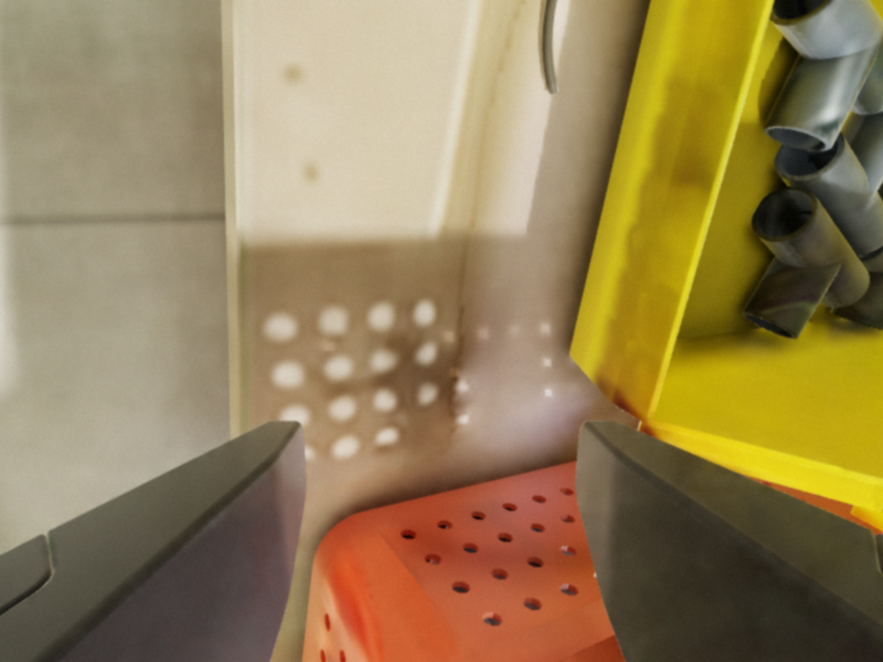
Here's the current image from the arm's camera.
Compute the up-down displacement of the tee pipe fitting located at (852, 33) from the gripper's pointing axis in the gripper's own frame. In mm, please. Leave out the unit. Count down as positive.
-69
How big is the sideways gap from the hand to point (839, 1), and which way (mm)? Leave out the unit. Use signs: + is right.
116
How far laterally do the gripper fingers have to travel to be aligned with the tee pipe fitting located at (852, 33) (mm)? Leave out the unit. Positive means right.
127
Quick one: depth of the tee pipe fitting located at (852, 33) (mm)? Leave out the unit.
189
What distance along the pointing axis separates the jaws from point (839, 1) (mm)? Leave out the unit.
125
